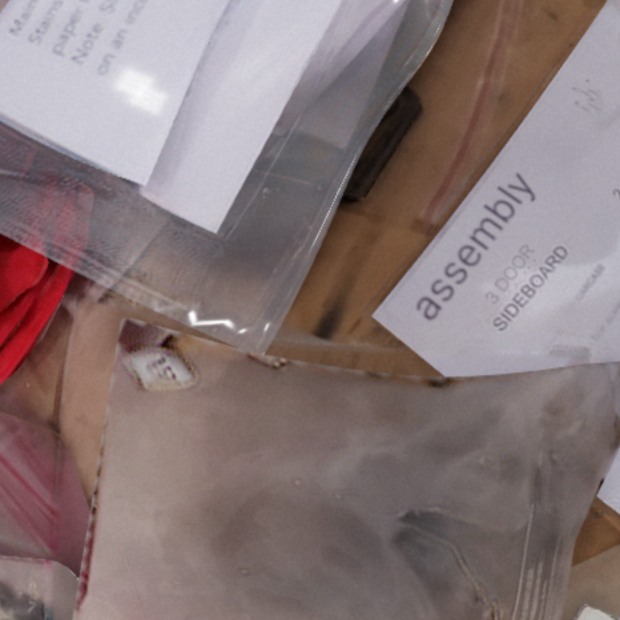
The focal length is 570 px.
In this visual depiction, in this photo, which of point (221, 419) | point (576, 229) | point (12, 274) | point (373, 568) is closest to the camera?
point (373, 568)

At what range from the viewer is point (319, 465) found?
0.19 meters

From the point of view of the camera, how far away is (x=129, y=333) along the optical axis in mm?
221

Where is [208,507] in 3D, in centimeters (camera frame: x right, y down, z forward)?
(-3.6, 7.2, 19.6)

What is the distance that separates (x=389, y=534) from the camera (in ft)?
0.57

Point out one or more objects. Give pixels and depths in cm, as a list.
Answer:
- clear plastic bag (60,105): 15.7 cm

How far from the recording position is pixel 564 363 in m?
0.24

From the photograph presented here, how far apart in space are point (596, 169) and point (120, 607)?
11.71 inches

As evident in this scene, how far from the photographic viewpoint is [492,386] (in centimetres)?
18.7

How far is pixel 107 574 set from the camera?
0.22 metres

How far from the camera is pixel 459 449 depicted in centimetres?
18.2

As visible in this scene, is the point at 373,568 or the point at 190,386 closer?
the point at 373,568

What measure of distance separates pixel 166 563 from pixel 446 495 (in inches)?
4.26

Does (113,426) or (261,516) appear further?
(113,426)

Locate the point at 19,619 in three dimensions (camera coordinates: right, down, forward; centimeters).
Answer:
(-15.0, 17.3, 24.7)

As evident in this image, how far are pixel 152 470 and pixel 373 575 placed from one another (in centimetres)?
8.9

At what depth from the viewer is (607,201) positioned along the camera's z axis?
0.24 metres

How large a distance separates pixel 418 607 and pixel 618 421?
102 millimetres
